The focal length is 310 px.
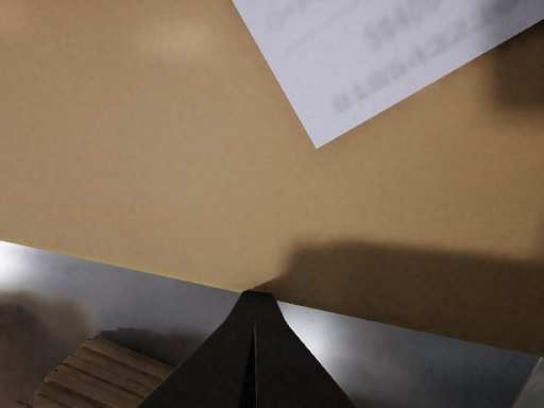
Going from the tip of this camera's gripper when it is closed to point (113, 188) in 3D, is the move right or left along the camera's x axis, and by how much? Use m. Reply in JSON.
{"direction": "left", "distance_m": 0.041}

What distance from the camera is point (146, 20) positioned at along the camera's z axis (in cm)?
7.3

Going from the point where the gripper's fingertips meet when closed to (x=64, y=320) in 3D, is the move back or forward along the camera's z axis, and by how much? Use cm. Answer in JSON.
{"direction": "forward", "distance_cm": 13.9}

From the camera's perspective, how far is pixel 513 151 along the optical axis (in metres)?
0.070

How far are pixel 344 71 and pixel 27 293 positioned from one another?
0.967ft

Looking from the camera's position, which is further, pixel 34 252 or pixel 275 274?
pixel 34 252

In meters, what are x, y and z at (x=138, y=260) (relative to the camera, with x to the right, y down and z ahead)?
(-0.041, 0.018, 0.097)

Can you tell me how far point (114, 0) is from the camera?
0.073m

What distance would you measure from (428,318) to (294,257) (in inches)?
1.62

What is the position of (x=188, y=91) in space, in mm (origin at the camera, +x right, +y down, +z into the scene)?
(-21, -28, 77)

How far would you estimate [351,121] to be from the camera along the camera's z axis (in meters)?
0.072

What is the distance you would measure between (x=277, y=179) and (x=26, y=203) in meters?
0.079

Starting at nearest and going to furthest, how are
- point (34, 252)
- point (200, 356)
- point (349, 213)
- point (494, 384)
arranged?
point (200, 356) < point (349, 213) < point (494, 384) < point (34, 252)

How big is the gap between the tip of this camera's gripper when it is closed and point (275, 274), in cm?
2.5

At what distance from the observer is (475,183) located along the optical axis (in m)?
0.074

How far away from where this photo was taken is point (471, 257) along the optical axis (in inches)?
3.15

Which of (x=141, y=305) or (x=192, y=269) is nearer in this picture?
(x=192, y=269)

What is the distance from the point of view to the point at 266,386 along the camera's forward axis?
0.053 metres

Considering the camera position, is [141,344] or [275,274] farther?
[141,344]

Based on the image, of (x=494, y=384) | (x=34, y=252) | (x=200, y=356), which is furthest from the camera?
(x=34, y=252)

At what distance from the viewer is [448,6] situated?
6.2 cm

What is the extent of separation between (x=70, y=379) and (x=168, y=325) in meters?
0.067

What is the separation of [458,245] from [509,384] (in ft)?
0.681

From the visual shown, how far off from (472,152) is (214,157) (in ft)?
0.203

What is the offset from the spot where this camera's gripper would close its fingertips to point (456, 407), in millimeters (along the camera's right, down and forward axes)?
(137, 115, 112)

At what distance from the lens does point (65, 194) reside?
0.305 ft

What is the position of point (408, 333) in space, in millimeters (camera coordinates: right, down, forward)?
(92, 87, 212)
